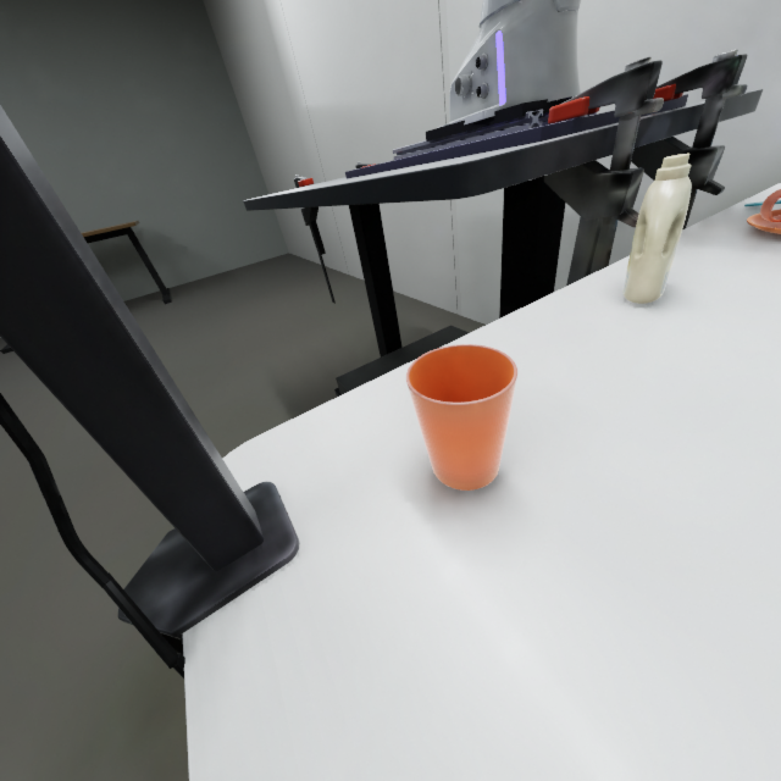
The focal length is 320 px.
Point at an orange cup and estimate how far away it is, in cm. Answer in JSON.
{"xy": [443, 387], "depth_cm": 14.7}
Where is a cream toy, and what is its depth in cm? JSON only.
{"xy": [659, 251], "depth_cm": 22.4}
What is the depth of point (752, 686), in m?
0.081
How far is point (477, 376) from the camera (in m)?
0.142
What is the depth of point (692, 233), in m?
0.360
